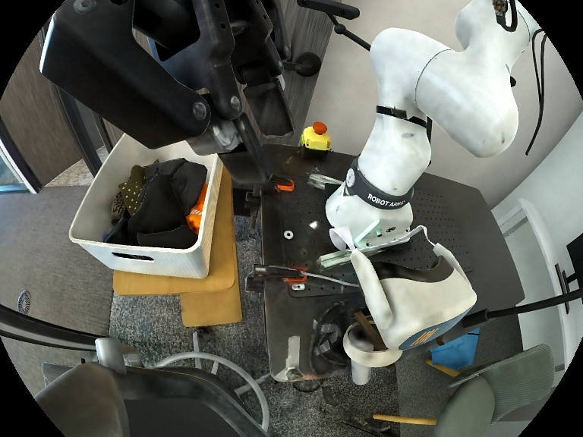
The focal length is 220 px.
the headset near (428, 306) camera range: 19.1 cm.
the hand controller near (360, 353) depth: 23.8 cm.
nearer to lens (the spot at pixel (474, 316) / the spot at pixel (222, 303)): The spot at pixel (474, 316).
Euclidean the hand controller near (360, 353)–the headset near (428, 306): 11.0 cm.
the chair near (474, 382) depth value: 53.4 cm.
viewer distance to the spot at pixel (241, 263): 116.6 cm.
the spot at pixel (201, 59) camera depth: 5.5 cm.
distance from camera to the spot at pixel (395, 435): 70.9 cm.
